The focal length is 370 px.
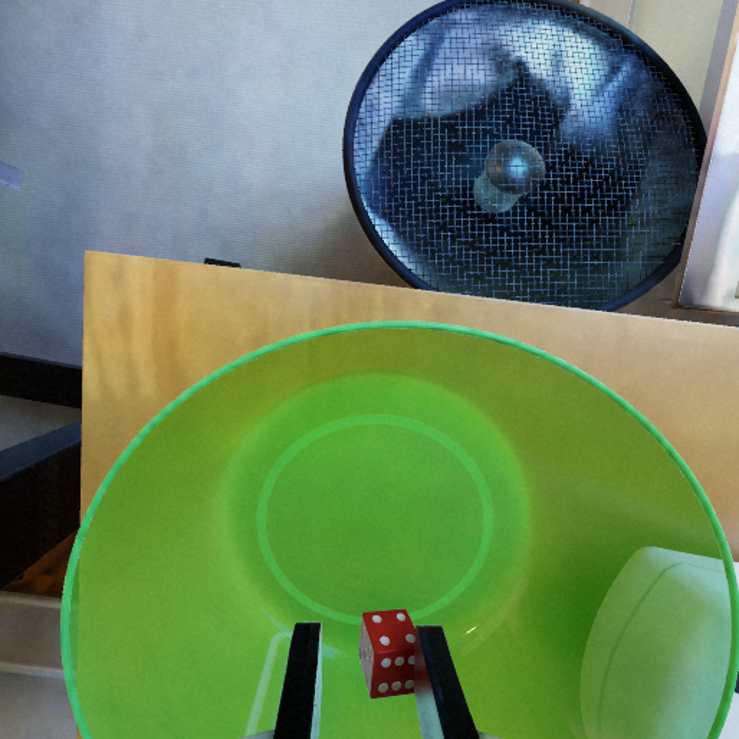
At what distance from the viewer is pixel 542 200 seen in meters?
0.509

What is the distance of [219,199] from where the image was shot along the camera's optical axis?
0.797m

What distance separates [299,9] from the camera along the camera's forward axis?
0.756 meters

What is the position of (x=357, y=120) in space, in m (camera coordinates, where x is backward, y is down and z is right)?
(-0.404, -0.275, -0.017)

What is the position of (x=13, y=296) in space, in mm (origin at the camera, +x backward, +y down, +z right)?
(-794, -169, -835)

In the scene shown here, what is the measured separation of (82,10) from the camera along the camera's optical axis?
0.725 m

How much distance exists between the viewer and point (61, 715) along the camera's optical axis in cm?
68.9

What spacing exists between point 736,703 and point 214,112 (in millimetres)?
1020

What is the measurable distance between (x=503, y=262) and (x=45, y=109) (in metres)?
1.010

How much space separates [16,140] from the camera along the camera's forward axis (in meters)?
0.749

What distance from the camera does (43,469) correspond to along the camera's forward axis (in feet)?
1.056

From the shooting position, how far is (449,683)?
8.4 centimetres

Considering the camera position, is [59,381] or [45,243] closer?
[59,381]

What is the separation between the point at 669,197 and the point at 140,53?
100.1 centimetres

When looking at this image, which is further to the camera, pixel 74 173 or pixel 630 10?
pixel 74 173

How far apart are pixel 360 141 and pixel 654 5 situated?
588 millimetres

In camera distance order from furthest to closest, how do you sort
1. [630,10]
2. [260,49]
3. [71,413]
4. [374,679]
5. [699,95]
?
[71,413] > [260,49] > [630,10] > [699,95] > [374,679]

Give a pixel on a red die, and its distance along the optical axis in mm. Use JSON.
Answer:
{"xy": [380, 669], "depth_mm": 99}
